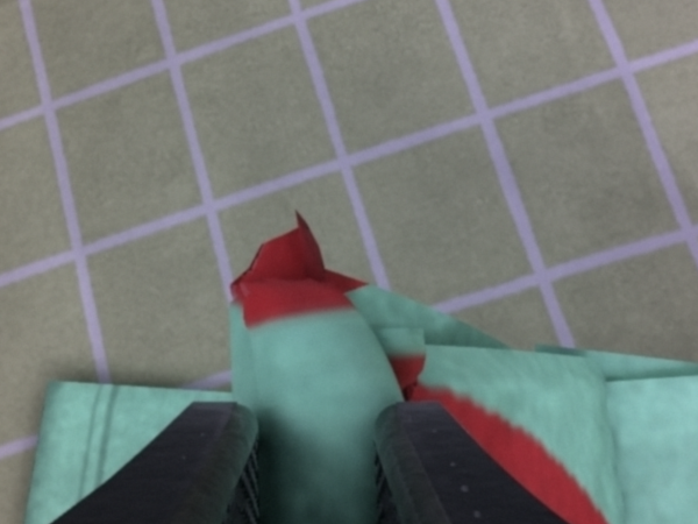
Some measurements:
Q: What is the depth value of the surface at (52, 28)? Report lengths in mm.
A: 320 mm
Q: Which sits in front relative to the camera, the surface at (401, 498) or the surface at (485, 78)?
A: the surface at (401, 498)
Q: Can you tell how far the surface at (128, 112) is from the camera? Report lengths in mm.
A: 307 mm
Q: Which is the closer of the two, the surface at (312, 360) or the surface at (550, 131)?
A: the surface at (312, 360)
